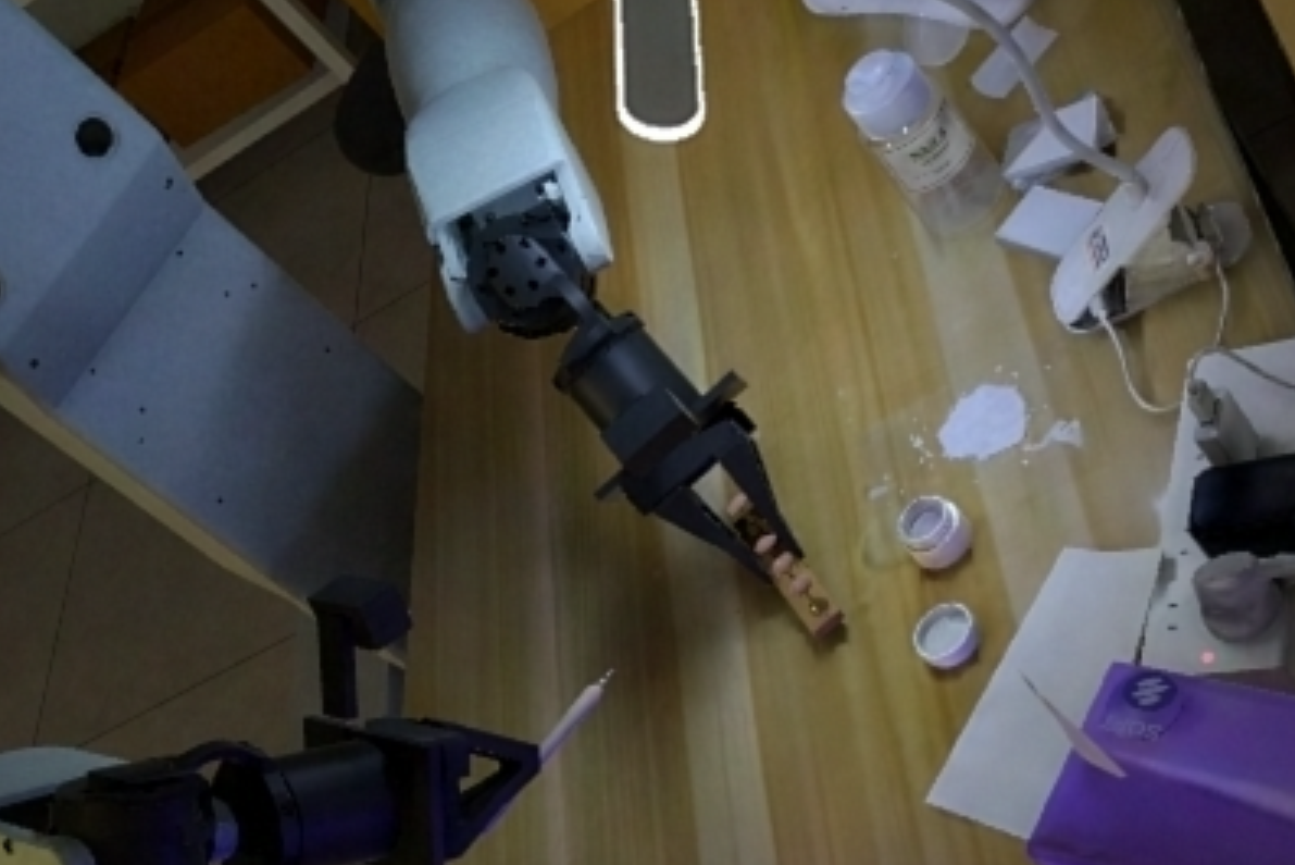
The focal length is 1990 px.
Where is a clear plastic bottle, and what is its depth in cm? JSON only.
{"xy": [954, 200], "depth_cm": 117.4}
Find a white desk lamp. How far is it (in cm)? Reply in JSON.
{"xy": [1166, 233], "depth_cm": 103.9}
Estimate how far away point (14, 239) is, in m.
1.238
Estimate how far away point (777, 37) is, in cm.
144.0
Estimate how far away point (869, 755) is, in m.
1.027
